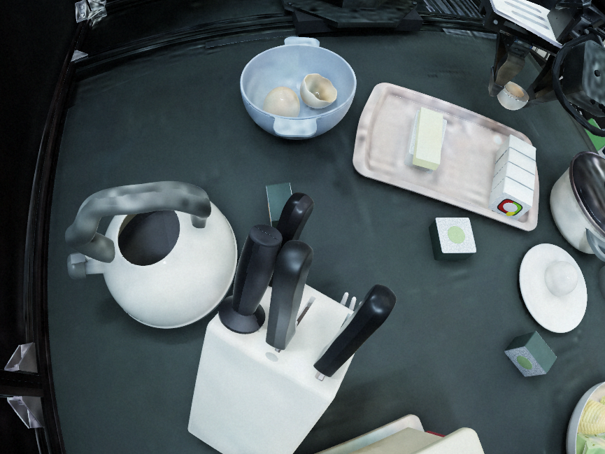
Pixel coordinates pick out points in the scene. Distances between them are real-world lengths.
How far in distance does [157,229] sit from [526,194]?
373 millimetres

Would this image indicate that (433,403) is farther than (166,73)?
No

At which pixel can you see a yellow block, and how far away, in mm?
(429, 129), 351 mm

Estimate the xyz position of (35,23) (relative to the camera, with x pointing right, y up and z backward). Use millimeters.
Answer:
(-361, 284, -339)

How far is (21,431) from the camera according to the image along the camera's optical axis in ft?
0.699

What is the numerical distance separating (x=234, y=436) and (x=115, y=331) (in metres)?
0.158

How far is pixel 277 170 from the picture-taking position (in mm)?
364

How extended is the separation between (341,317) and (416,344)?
135mm

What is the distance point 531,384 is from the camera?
0.901 feet

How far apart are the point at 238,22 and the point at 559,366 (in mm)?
584

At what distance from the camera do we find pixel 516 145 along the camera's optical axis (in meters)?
0.349

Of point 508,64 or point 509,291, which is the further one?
point 509,291

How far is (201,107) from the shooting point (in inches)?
15.80

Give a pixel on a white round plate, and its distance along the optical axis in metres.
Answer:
(573, 308), 0.303 metres

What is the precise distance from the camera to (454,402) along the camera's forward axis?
0.269m

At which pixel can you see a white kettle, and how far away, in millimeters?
(140, 252), 320 millimeters

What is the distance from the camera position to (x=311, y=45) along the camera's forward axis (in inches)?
14.69

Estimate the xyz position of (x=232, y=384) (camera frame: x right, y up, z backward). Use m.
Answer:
(-0.039, -0.083, -0.177)

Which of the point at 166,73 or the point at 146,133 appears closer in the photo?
the point at 146,133

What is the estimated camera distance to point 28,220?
0.315 meters
